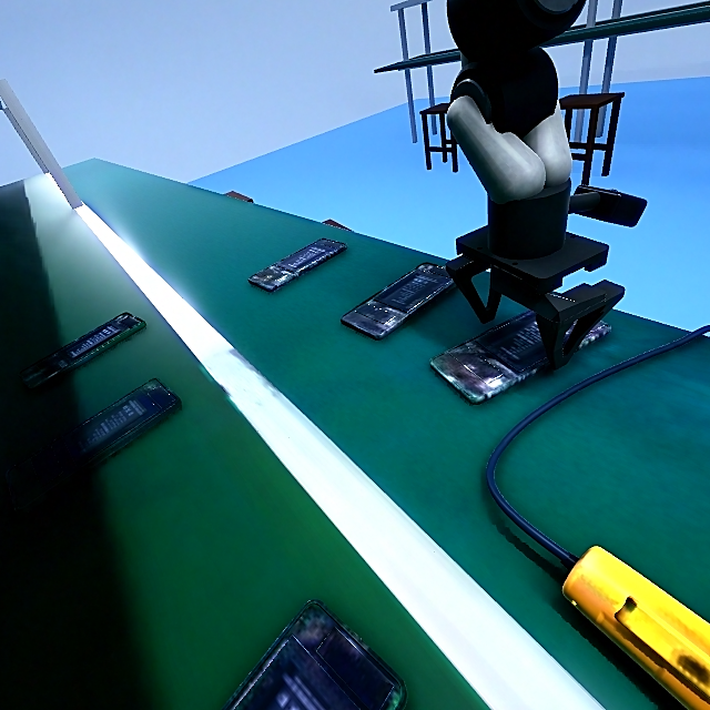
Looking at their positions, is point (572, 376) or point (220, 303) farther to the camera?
point (220, 303)

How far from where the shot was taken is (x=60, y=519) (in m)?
0.34

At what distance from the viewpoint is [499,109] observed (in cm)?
25.7

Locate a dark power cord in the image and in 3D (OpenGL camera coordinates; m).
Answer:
[556, 551], at (0.112, -0.110, -0.223)

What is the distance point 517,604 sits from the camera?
227 millimetres

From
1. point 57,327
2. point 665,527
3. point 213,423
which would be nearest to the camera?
point 665,527

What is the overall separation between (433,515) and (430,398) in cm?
11.2

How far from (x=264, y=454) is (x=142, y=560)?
0.11m

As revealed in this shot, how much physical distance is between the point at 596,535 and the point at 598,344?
191 millimetres

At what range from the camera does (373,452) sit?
1.085ft

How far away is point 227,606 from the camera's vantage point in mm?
255

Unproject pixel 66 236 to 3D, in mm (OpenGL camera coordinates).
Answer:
(-832, 340, -1153)

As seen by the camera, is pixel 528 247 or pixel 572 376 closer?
pixel 528 247

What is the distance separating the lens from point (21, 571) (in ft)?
1.01

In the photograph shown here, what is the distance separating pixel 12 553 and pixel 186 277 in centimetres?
49.7

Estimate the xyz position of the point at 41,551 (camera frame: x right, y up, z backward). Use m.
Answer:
(-0.249, -0.156, -0.318)

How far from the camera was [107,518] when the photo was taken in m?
0.33

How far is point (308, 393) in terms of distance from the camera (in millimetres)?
405
